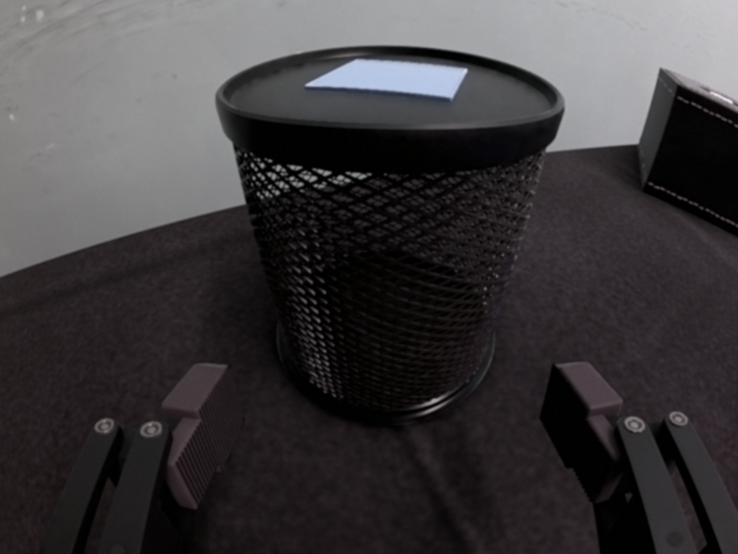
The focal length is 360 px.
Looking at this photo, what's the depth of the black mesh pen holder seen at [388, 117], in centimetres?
Approx. 6.1 cm
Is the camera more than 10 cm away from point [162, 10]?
Yes
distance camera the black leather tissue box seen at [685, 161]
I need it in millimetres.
Approx. 192 mm
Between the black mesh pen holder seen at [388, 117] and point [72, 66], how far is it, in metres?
Approx. 0.483 m
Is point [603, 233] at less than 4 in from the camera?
No
